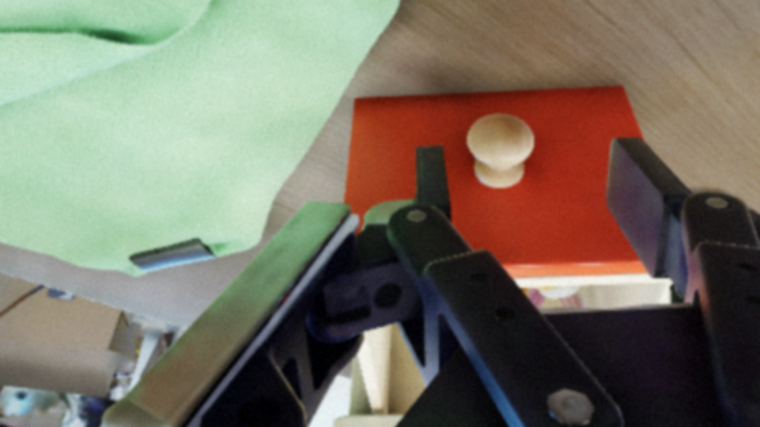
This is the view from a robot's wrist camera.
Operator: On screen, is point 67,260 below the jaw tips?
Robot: Yes.
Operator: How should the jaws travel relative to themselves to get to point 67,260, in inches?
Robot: Left: 9 inches, down: 5 inches, forward: 5 inches.
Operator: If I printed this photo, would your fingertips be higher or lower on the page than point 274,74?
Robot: Lower.
